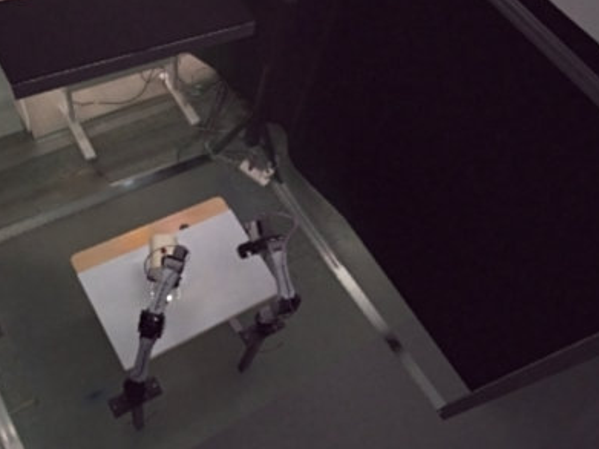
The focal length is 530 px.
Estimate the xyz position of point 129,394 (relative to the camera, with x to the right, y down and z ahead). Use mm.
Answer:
(-666, 666, 2027)

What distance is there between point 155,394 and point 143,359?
0.26 metres

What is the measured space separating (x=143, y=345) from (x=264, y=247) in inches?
22.99

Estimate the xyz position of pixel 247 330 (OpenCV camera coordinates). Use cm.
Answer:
(-23.2, 47.2, 235.8)

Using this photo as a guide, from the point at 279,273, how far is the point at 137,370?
0.66m

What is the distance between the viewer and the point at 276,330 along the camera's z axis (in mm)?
2386

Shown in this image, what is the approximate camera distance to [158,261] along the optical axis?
2.22 meters

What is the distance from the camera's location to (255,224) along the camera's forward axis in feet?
7.15

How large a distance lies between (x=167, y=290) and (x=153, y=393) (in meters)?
0.49

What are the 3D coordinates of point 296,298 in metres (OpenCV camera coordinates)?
(-0.011, 0.276, 1.995)

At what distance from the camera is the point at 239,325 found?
301.9cm

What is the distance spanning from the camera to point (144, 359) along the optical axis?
1.95 m

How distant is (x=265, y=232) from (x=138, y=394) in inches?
32.00

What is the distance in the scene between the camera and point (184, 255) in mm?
2103

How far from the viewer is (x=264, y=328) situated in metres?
2.32

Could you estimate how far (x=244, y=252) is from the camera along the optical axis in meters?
2.16

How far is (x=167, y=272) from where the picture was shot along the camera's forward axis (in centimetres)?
197.4

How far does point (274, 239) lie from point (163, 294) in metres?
0.46
